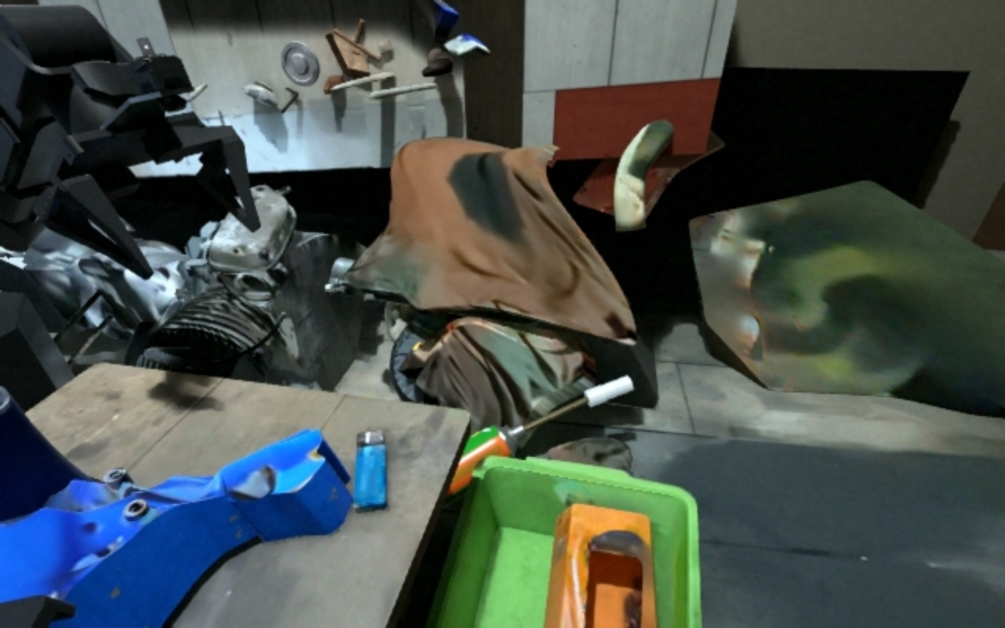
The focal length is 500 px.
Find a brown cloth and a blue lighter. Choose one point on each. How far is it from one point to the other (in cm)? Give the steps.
Brown cloth: at (453, 197), depth ~ 59.6 cm
Blue lighter: at (366, 476), depth ~ 39.3 cm
Gap in the image plane ~ 27.4 cm
Depth gap = 59.6 - 39.3 = 20.3 cm
Distance = sqrt(gap in the image plane**2 + depth gap**2) = sqrt(27.4**2 + 20.3**2) = 34.1 cm
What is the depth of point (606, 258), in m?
1.225
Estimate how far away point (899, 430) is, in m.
0.734
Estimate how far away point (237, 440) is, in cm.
44.0
